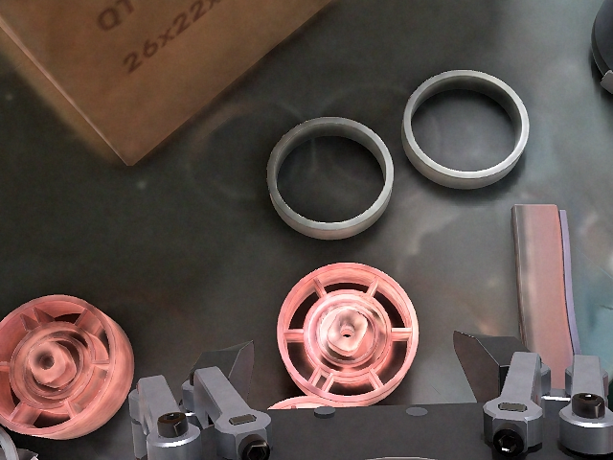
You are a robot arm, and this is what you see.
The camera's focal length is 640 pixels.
Prompt: Set the gripper width for the grey ring @ x=496, y=90: how wide is it?
Response: About 5.7 cm, judging by the image.

Prompt: depth of the grey ring @ x=496, y=90
Response: It's 30.1 cm away.

